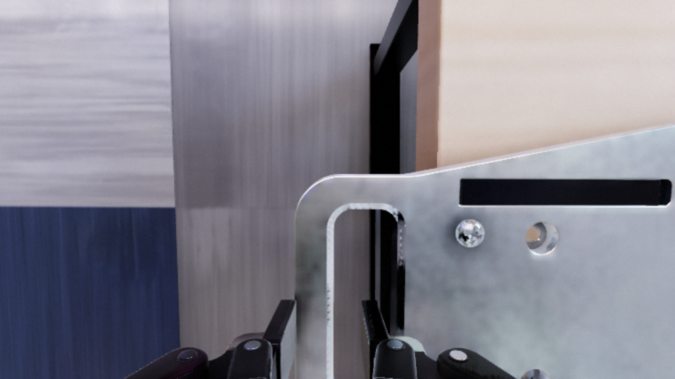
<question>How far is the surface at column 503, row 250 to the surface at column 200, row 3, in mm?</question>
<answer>986 millimeters</answer>
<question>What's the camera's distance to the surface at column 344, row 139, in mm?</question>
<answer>889 millimeters</answer>
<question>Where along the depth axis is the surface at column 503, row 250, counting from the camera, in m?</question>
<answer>0.145 meters</answer>
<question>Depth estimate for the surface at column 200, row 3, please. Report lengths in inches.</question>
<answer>33.6 inches</answer>
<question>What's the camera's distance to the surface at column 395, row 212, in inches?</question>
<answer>5.7 inches</answer>
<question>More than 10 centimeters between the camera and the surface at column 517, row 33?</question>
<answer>yes</answer>
